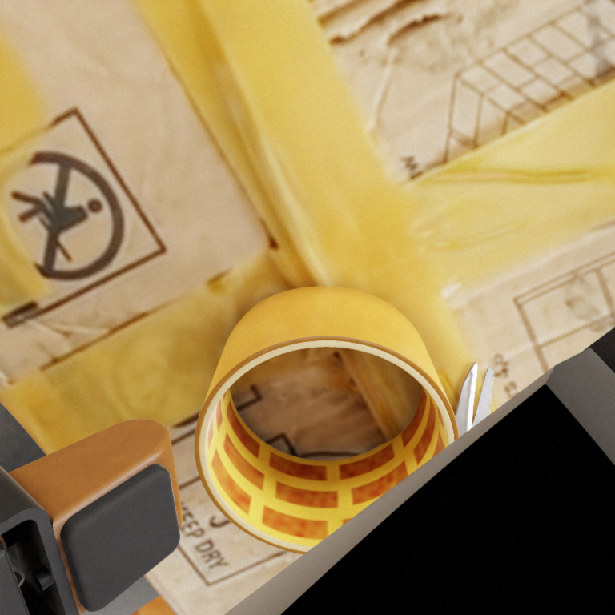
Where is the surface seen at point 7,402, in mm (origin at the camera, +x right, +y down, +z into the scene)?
(-118, 37, 210)

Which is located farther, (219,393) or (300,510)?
(300,510)

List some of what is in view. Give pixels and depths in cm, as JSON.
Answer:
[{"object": "tape roll", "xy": [243, 489], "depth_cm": 18.8}]

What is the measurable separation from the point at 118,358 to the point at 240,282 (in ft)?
0.190

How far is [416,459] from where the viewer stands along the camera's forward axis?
0.193 metres

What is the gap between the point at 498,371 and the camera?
20.6cm

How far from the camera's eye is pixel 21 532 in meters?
0.097

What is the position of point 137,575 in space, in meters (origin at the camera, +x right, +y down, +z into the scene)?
(-0.033, 0.052, 0.104)

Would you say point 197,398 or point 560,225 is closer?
point 560,225

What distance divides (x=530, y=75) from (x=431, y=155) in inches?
1.52

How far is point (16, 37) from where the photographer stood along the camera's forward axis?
164 millimetres

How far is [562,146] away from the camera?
17.7 cm

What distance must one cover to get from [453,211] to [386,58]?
0.053m

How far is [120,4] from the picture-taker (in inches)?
6.34

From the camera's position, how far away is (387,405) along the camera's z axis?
0.686ft

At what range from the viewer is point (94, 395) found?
0.211 meters

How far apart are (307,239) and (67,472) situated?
11.0 centimetres

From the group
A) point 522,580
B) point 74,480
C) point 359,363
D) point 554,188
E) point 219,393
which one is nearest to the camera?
point 522,580
